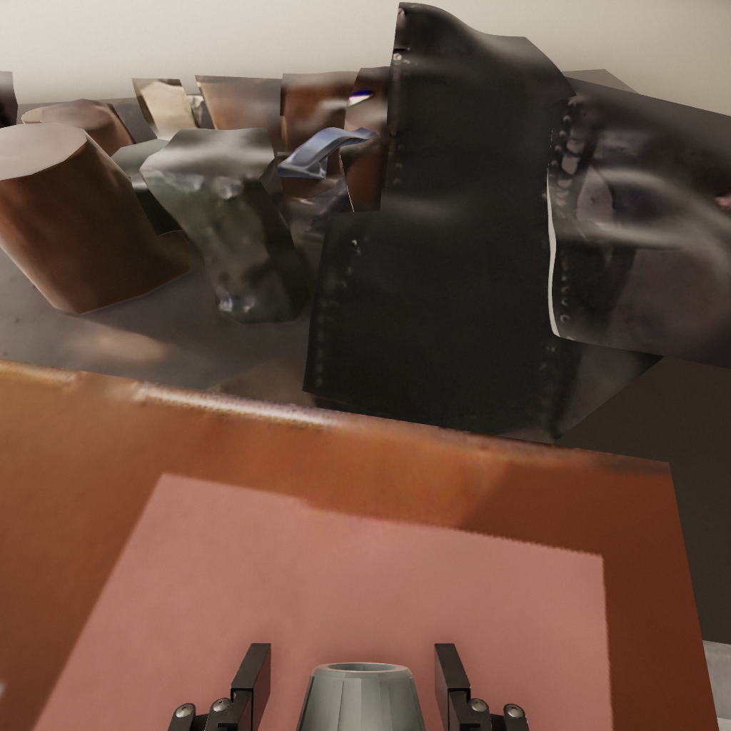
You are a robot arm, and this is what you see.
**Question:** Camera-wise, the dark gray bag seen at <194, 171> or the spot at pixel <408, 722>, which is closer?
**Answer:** The spot at pixel <408, 722>.

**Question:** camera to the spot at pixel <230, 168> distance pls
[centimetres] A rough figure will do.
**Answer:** 94 centimetres.

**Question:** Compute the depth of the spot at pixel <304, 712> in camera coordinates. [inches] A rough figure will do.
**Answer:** 5 inches.

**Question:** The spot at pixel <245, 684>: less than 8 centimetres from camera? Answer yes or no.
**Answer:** No.

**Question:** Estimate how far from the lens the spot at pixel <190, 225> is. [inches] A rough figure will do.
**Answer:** 41 inches.

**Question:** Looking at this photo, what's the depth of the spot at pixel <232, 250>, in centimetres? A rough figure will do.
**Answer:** 114 centimetres.

